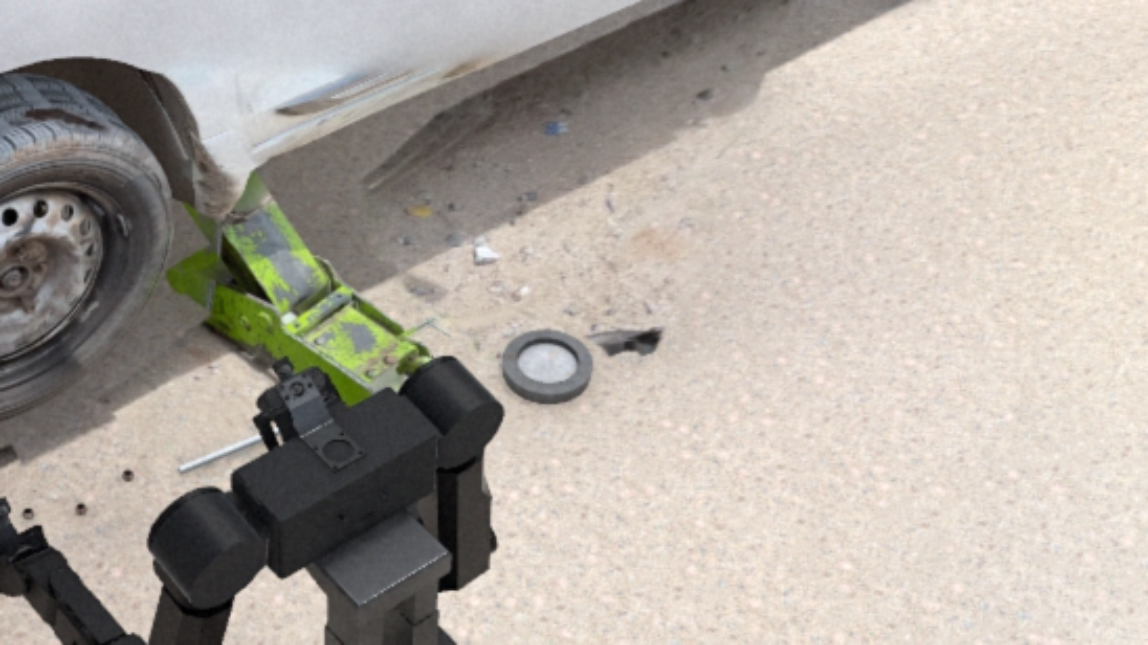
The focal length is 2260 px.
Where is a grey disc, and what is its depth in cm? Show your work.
Location: (552, 357)
Opposite edges: (502, 366), (592, 366)
Span in pixels = 592 − 502 = 90 px
Real span ≈ 17.8 cm
Distance = focal length × real span / span in pixels = 2260 × 17.8 / 90 = 447.0 cm
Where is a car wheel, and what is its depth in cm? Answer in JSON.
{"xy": [11, 158], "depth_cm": 375.9}
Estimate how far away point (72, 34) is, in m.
3.687
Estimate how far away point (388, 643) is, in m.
3.154
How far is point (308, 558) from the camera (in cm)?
297.1
